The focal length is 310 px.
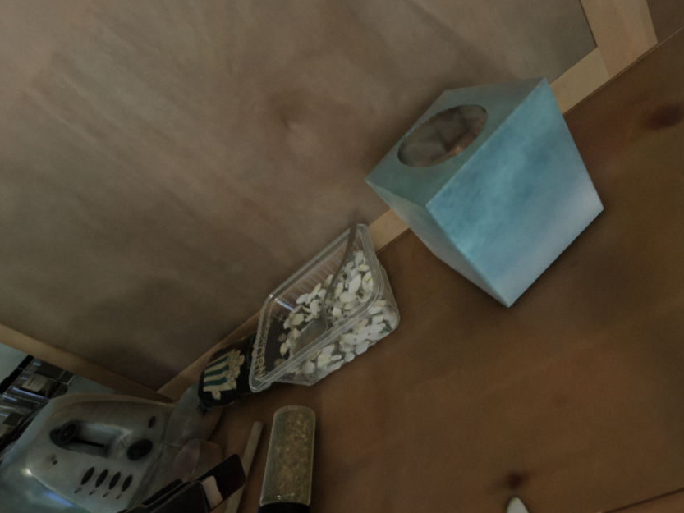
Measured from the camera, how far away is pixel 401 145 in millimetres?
280

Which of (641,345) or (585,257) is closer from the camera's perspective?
(641,345)

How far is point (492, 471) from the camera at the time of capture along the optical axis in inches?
7.85

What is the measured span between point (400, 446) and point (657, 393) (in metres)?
0.171

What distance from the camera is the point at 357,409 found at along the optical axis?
0.994ft

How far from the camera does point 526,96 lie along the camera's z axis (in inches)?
7.09

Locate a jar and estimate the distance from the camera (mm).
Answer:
[288,449], 286 mm

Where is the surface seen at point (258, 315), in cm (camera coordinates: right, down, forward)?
(-12.9, 8.9, 49.8)

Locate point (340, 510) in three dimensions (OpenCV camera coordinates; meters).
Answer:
(0.000, 0.202, 0.260)

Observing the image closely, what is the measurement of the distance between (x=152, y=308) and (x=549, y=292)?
0.518 meters

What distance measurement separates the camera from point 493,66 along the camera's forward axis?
0.299 meters

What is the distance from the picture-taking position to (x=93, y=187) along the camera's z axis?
37.6cm

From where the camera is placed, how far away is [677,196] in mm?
204

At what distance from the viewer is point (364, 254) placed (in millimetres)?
376

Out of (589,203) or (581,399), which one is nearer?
(581,399)

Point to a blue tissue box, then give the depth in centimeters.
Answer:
(446, 177), 19.2 centimeters

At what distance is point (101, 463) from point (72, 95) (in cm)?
43.4

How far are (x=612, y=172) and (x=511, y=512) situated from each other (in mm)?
266
